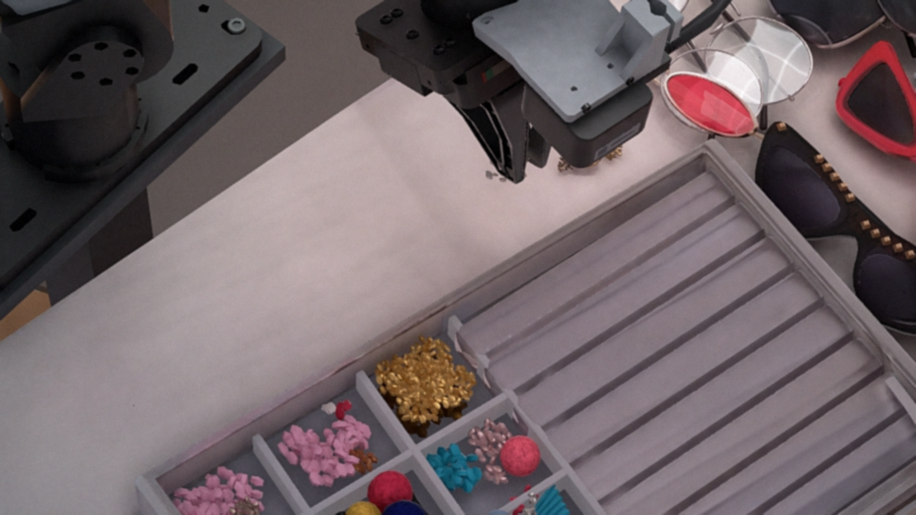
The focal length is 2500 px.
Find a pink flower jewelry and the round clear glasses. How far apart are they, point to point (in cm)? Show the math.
Pink flower jewelry: pixel (314, 454), depth ≈ 111.7 cm
Round clear glasses: pixel (748, 92), depth ≈ 123.4 cm
Difference in the image plane ≈ 26.8 cm
Depth difference = 123.4 - 111.7 = 11.7 cm
Distance = √(difference in the image plane² + depth difference²) = √(26.8² + 11.7²) = 29.2 cm
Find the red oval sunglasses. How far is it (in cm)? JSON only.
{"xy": [729, 113], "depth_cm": 122.3}
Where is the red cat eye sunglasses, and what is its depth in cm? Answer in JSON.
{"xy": [877, 112], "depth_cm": 123.0}
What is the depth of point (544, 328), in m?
1.150
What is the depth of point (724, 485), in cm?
111.4
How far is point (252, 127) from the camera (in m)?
1.631
